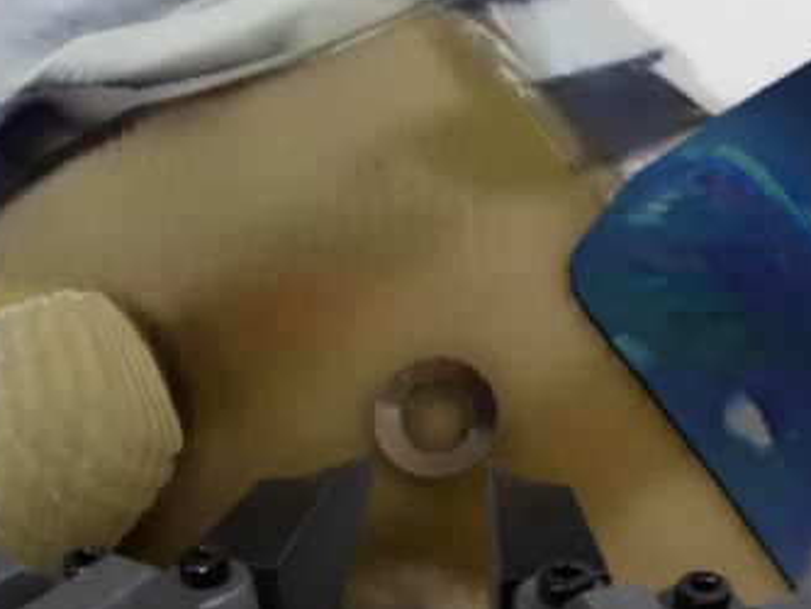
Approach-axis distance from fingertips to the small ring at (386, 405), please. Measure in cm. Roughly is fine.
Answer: That'd be 3 centimetres.
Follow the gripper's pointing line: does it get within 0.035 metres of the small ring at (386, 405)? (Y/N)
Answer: Y
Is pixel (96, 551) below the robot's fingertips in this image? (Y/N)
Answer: Y.
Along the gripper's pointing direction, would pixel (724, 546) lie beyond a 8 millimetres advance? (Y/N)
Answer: Y
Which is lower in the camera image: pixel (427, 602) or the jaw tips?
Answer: Pixel (427, 602) is lower in the camera image.
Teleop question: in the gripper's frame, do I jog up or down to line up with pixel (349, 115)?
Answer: It's up.
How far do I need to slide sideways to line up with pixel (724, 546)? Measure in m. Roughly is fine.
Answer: About 0.08 metres right.
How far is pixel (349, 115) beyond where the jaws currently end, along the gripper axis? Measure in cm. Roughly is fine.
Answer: That'd be 7 centimetres.
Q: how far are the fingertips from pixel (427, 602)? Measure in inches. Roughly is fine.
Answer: About 2 inches straight-line.
